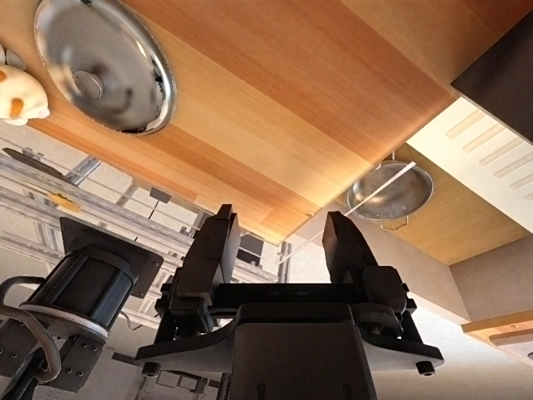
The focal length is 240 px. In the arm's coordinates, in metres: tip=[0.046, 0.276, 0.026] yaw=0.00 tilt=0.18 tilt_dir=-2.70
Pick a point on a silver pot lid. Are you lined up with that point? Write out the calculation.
Silver pot lid: at (123, 101)
Spot straight below the gripper: (292, 147)
Error right in the picture ~ -0.114 m
Error up in the picture ~ 0.033 m
Picture right, in the arm's axes = (cos(yaw), sin(yaw)) = (cos(0.00), sin(0.00)) = (1.000, 0.000)
Picture up, in the arm's axes = (-sin(yaw), cos(yaw)) = (0.000, 1.000)
Move = error right * picture right + error up * picture up = -0.114 * (1.000, 0.000) + 0.033 * (0.000, 1.000) = (-0.114, 0.033) m
Goal = tip + move = (0.046, 0.276) + (-0.114, 0.033) = (-0.068, 0.309) m
Distance to move = sqrt((-0.114)**2 + 0.033**2) = 0.119 m
Lined up (within 0.02 m)? 0.119 >= 0.02, so no
